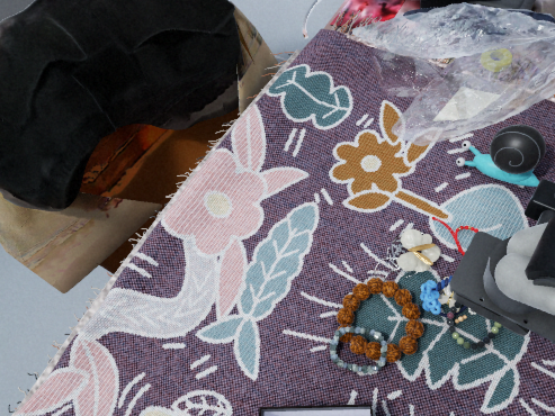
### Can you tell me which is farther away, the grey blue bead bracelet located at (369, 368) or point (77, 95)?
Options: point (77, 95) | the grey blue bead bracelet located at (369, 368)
point (77, 95)

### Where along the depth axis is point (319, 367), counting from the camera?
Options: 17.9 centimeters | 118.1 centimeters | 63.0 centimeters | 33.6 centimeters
63.0 centimeters

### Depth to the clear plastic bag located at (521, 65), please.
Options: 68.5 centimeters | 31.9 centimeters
68.5 centimeters

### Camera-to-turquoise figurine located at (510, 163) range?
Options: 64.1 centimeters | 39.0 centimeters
64.1 centimeters

